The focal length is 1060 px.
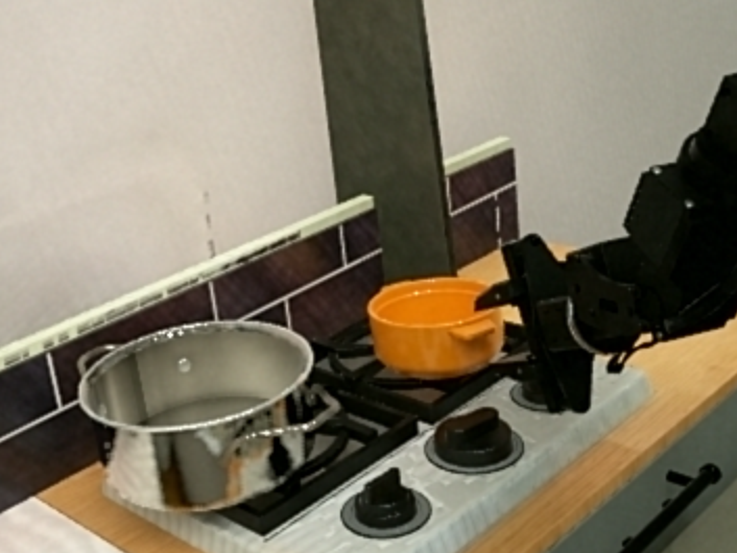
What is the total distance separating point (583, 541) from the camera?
2.092ft

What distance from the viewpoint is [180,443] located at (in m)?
0.568

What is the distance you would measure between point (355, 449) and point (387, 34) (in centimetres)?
33.1

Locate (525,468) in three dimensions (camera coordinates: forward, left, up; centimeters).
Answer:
(64.2, -9.2, -11.4)

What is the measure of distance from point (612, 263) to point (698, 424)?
0.250 m

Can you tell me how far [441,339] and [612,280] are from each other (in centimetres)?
19.5

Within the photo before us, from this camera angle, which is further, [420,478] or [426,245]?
[426,245]

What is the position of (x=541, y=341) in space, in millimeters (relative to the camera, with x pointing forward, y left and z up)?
(595, -95, -35)

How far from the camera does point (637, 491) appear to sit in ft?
2.228

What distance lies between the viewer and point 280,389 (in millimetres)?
685

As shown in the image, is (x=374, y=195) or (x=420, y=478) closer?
(x=420, y=478)

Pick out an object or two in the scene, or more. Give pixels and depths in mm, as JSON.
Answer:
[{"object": "silver metal pot", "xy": [245, 399], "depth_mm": 698}, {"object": "orange pot", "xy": [433, 311], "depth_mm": 777}]

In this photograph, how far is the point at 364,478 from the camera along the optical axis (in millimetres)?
641

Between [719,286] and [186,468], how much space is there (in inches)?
11.37

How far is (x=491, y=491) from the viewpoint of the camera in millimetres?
620

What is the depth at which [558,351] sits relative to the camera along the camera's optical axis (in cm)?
59.7

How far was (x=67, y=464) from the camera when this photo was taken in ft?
2.309

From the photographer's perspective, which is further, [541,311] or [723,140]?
[541,311]
